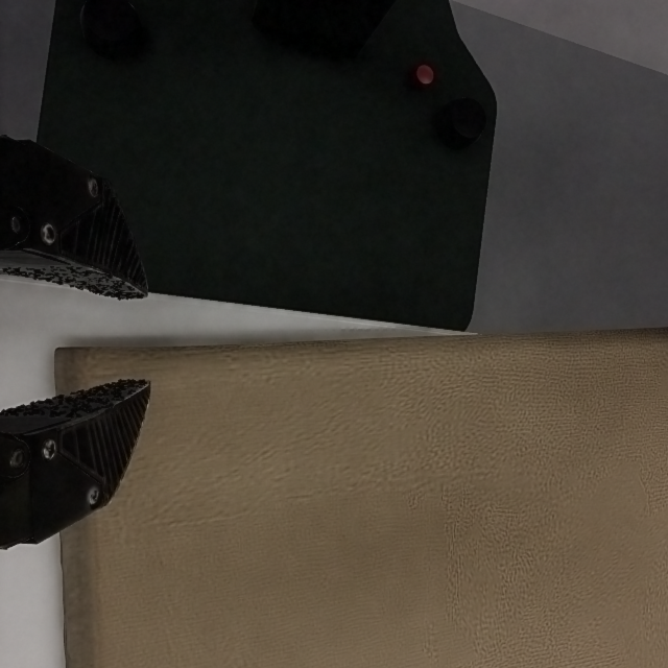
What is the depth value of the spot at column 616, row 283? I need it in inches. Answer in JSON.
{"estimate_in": 51.4}
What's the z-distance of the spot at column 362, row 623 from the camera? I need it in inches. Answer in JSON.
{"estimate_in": 10.1}
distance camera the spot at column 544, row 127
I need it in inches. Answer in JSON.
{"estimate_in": 48.6}
